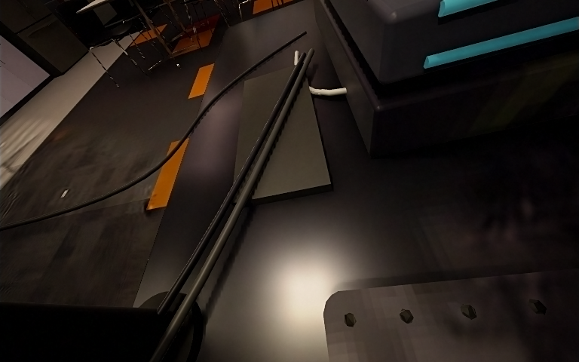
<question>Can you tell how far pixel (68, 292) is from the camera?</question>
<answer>approx. 109.1 centimetres</answer>
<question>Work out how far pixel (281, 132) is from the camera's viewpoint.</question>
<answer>approx. 18.6 centimetres</answer>
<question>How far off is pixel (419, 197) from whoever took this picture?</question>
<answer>approx. 13.2 centimetres</answer>
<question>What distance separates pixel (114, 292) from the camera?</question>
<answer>approx. 102.2 centimetres</answer>
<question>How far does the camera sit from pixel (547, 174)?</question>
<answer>approx. 12.0 centimetres</answer>
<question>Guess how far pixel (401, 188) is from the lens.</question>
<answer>approx. 13.8 centimetres</answer>
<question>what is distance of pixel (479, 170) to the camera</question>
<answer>approx. 13.1 centimetres</answer>
